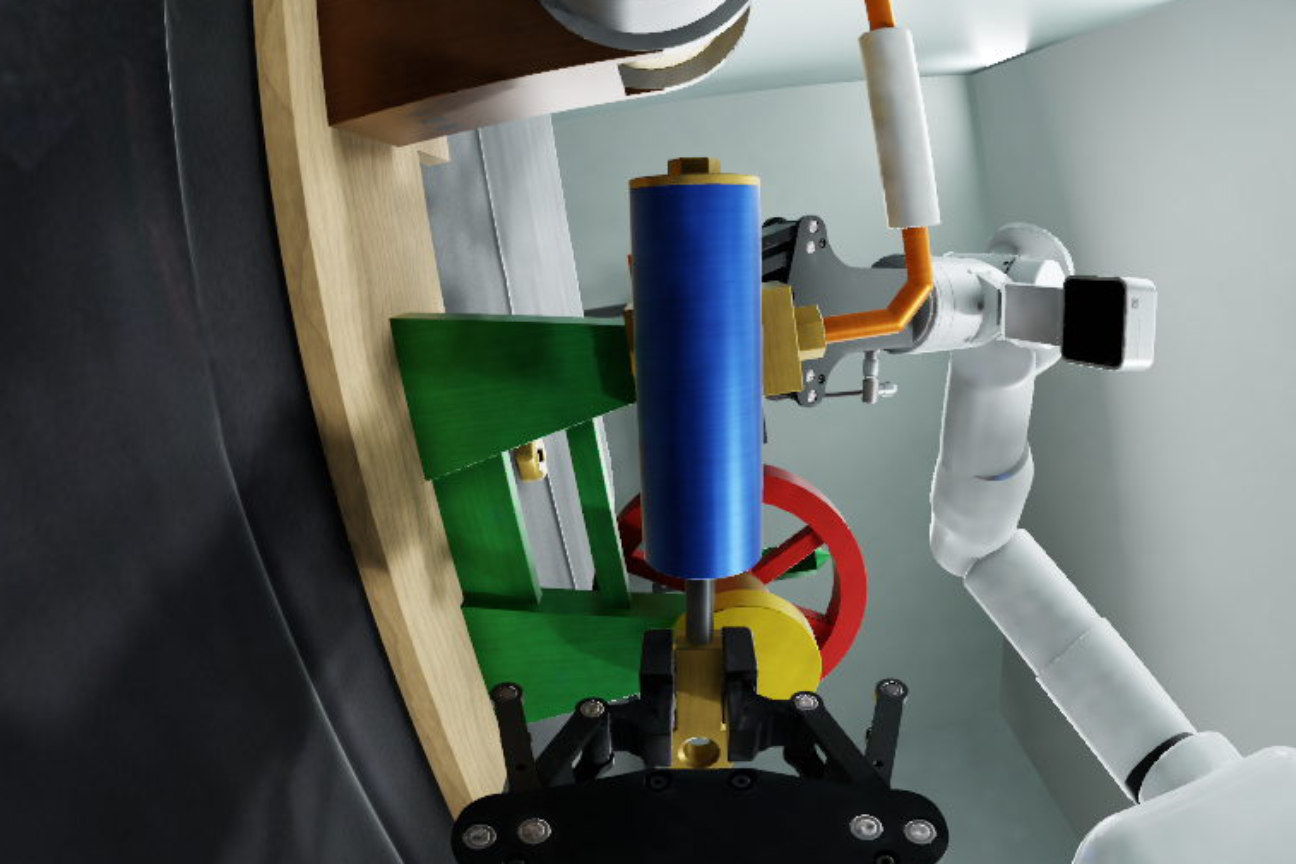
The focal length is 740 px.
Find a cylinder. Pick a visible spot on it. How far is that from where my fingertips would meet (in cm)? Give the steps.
Where the fingertips would meet: pixel (697, 655), depth ≈ 18.2 cm
Cylinder: pixel (714, 402), depth ≈ 15.1 cm
Forward = object depth − fingertip depth = 15.1 − 18.2 = -3.1 cm
Right of the fingertips ≈ 0.3 cm
Down from the fingertips ≈ -6.3 cm
Distance = √(forward² + right² + down²) = √((-3.1)² + 0.3² + (-6.3)²) = 7.0 cm
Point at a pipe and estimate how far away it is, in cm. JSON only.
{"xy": [880, 62], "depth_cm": 19.4}
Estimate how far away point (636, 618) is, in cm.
23.2
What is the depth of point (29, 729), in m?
0.068
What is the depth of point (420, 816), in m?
0.188
